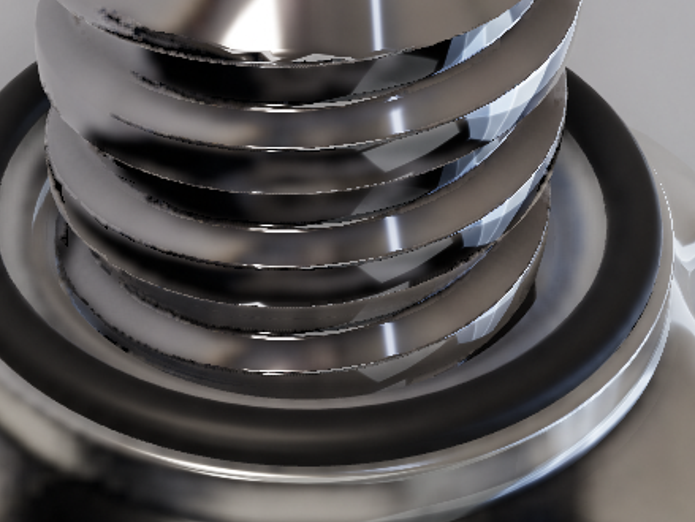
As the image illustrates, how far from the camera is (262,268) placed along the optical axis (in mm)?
74

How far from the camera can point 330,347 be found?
7.8 centimetres

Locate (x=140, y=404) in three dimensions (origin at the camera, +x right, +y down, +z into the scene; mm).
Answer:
(-9, 6, 75)

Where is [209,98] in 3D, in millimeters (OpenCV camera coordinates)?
(-6, -7, 71)

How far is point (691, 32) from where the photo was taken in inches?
6.64

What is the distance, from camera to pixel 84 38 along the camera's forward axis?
7.5cm

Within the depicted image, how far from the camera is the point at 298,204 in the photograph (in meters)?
0.074

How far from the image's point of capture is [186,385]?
3.06 inches

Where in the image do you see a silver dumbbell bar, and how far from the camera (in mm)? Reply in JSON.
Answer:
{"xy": [371, 139], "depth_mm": 70}

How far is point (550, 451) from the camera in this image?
7.8 cm

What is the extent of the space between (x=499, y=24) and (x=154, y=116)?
1.5 cm

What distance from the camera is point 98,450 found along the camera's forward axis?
0.076 m
